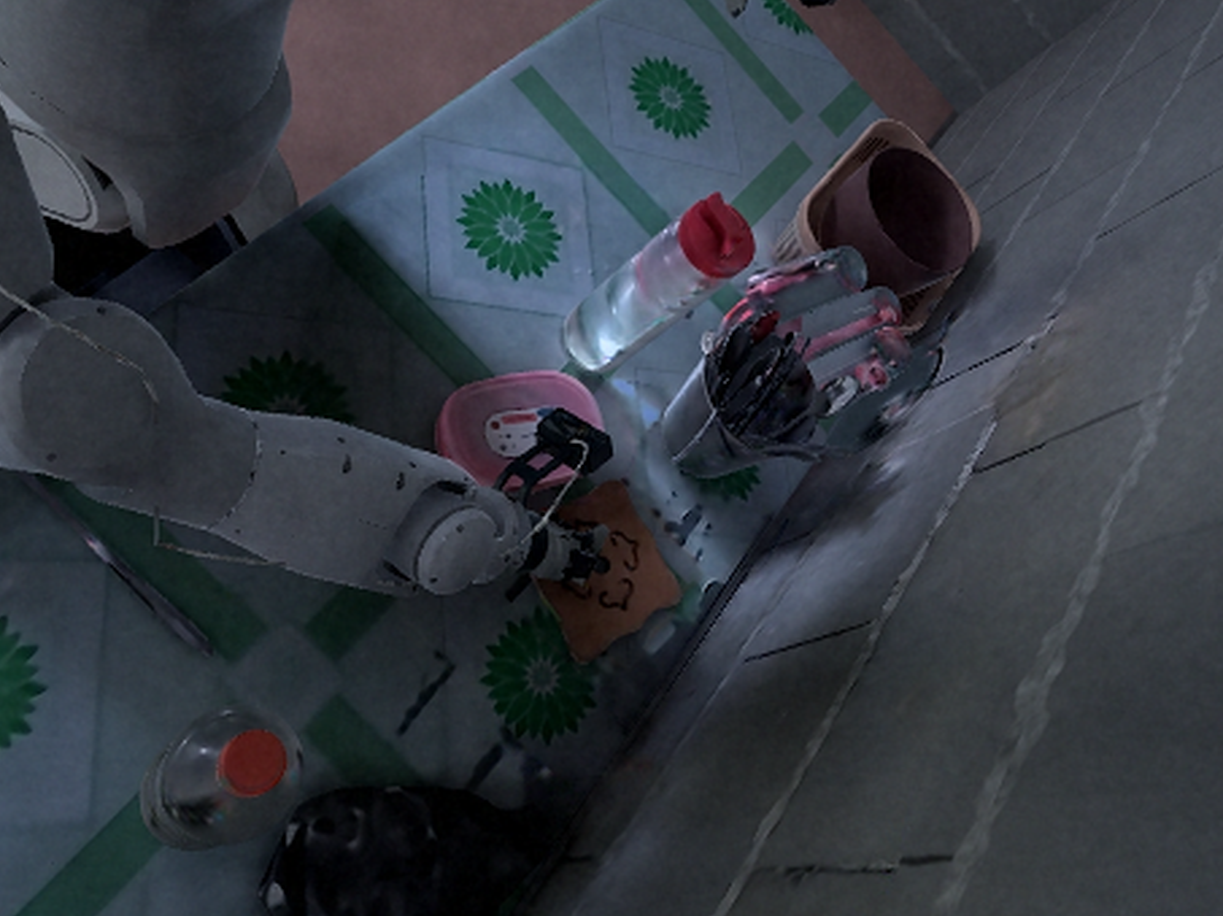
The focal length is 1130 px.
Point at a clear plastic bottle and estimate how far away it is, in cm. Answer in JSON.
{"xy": [209, 820], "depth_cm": 71.6}
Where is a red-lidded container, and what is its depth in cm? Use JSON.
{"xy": [662, 266], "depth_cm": 104.4}
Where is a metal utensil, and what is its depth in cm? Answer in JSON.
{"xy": [187, 628], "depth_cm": 90.6}
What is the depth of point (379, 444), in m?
0.82
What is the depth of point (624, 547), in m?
1.15
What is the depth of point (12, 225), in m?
0.59
